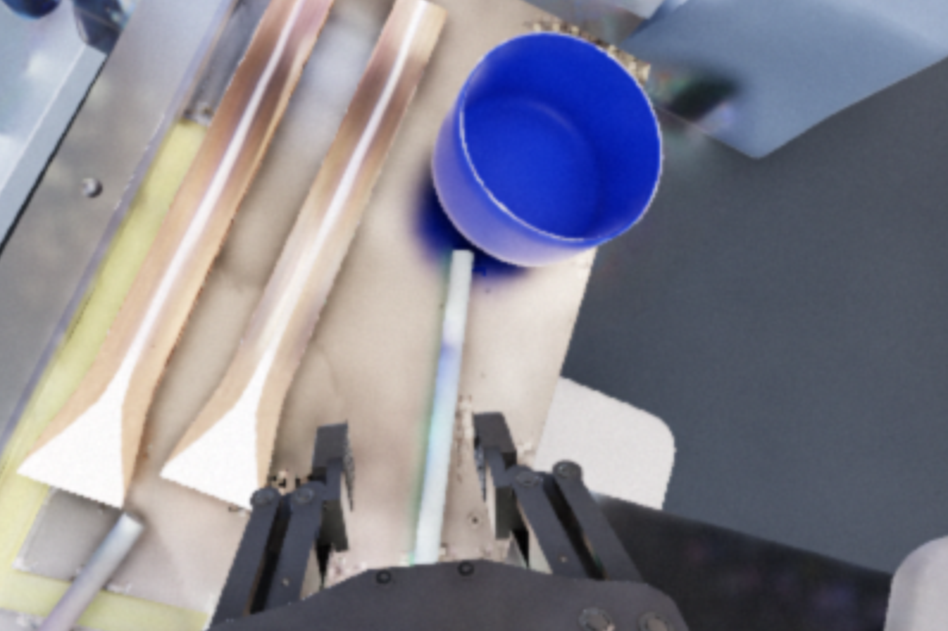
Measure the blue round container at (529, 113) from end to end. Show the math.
Physical size ≈ 12.7 cm
Edge pixels: (484, 252), (613, 57)
Apparent size = √((613 − 484)² + (252 − 57)²) = 234 px
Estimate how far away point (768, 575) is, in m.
0.391
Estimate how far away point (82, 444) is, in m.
0.303
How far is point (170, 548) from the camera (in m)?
0.315
